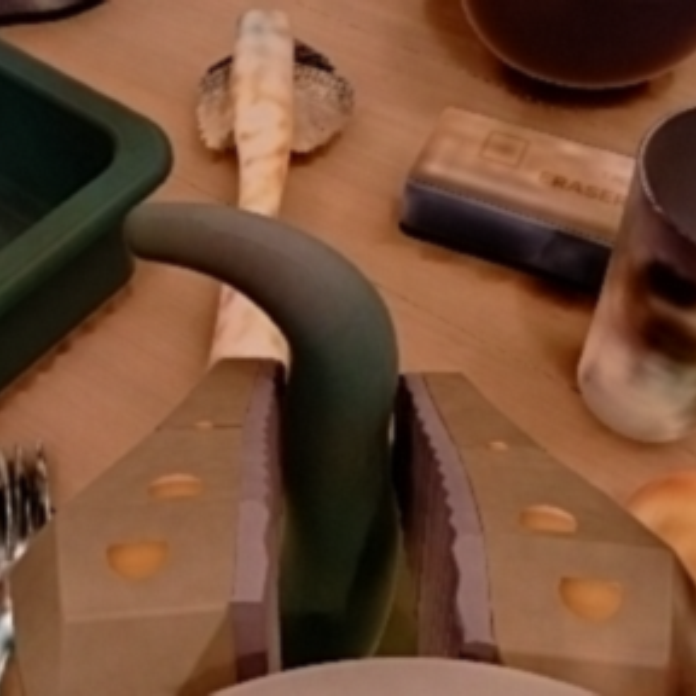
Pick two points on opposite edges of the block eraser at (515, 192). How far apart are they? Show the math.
True span ~ 6.2 cm
Endpoints: (495, 262), (534, 128)
Span in pixels = sqrt((534 - 495)**2 + (262 - 128)**2) = 140 px
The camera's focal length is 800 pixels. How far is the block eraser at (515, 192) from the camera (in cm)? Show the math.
Depth = focal length * true span / span in pixels = 800 * 6.2 / 140 = 35.4 cm
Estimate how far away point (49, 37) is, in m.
0.430
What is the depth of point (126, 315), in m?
0.322
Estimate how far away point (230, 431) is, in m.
0.126
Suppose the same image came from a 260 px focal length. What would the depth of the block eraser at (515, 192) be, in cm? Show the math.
Depth = focal length * true span / span in pixels = 260 * 6.2 / 140 = 11.5 cm
